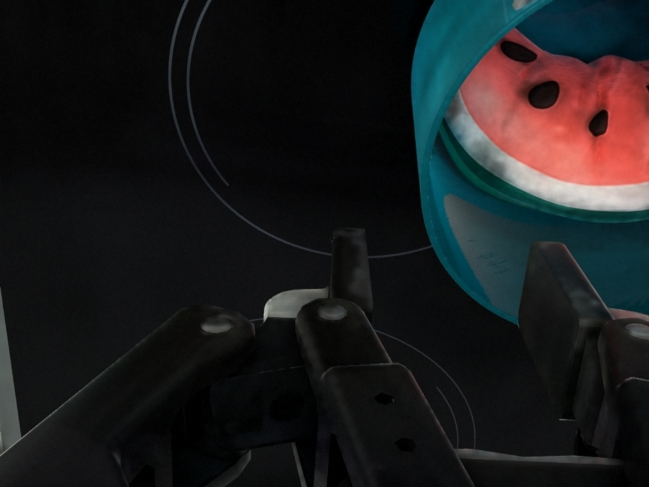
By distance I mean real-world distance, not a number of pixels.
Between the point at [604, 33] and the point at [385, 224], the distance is 10.6 centimeters.
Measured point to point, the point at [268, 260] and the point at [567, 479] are 22.7 centimeters apart.
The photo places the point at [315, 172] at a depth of 29.0 centimeters.
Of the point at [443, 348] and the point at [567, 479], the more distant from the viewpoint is the point at [443, 348].
